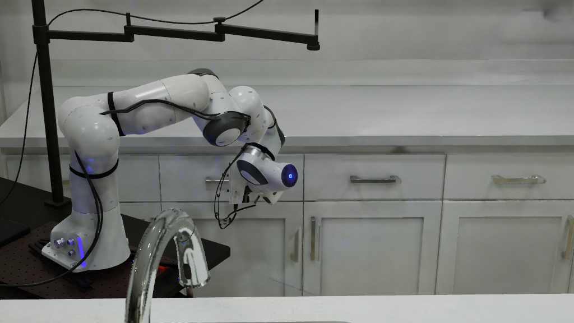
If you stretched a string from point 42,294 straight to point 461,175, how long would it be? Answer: Looks like 144 cm.
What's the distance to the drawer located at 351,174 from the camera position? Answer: Roughly 265 cm.
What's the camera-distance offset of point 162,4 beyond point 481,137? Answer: The gap is 46 cm.
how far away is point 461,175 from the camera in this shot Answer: I'd estimate 266 cm.
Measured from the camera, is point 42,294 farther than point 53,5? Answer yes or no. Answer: no
